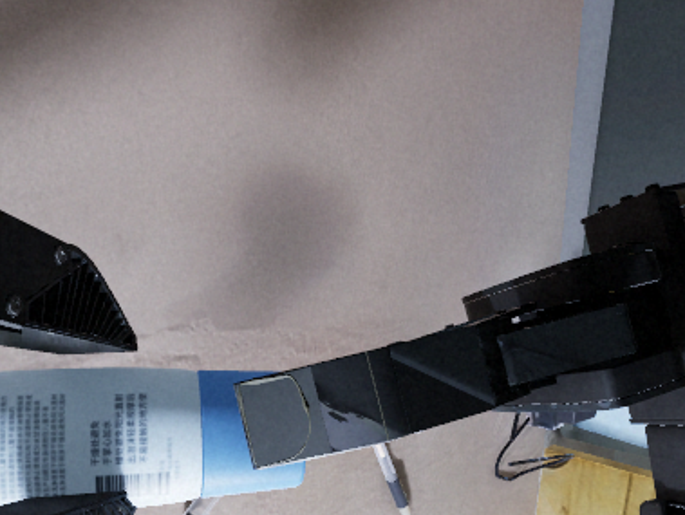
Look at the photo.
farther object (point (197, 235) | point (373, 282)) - Point (373, 282).
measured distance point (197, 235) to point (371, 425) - 18.3 cm.
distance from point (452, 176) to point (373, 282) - 12.0 cm.
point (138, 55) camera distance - 28.6 cm.
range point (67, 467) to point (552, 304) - 16.9 cm.
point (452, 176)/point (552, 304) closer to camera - Point (552, 304).
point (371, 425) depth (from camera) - 15.8 cm.
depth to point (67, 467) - 16.0 cm.
